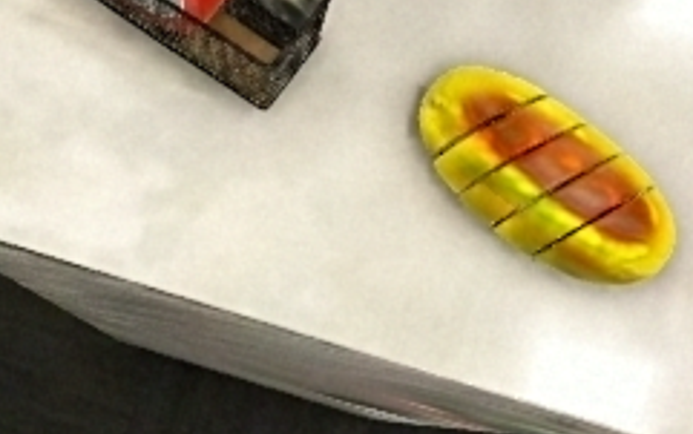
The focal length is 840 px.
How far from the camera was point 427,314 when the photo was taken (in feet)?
1.526

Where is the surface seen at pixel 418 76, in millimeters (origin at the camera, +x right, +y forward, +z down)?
(41, 495, -82)

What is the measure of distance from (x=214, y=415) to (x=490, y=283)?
3.506ft

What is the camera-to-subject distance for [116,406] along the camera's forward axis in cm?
143.0

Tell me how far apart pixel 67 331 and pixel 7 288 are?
5.29 inches

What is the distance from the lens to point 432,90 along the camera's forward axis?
0.477 m

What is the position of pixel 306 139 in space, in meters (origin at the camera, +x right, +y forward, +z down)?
(-0.023, 0.478, -0.044)

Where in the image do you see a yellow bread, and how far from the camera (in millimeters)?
(501, 162), 454 millimeters

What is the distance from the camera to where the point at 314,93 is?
1.589 ft

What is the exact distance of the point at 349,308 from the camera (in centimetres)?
46.0

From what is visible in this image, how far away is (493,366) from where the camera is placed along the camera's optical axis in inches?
18.25

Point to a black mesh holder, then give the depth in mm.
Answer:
(300, 44), 446 mm

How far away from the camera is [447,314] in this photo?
1.531 feet

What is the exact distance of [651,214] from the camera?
0.464 meters

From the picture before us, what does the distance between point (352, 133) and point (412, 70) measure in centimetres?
5.3

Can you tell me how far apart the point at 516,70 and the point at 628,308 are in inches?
5.82

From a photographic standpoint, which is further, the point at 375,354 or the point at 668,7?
the point at 668,7

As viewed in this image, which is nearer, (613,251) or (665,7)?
(613,251)
